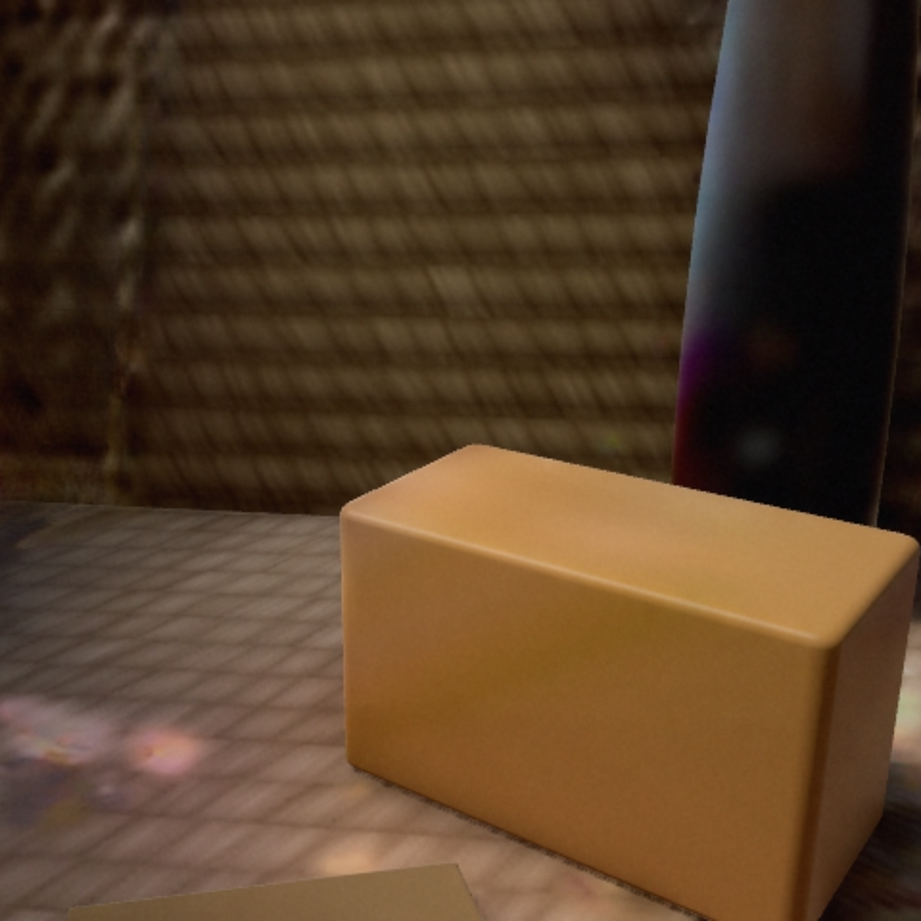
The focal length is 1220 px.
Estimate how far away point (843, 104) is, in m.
0.186
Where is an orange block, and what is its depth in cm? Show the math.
Pixel: (657, 766)
Endpoints: (343, 628), (892, 745)
Size in pixels = sqrt((892 - 343)**2 + (745 - 628)**2) = 561 px
Real size ~ 7.0 cm
Depth = focal length * real size / size in pixels = 1220 * 7.0 / 561 = 15.2 cm
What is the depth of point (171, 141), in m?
0.258
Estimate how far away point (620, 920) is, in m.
0.145
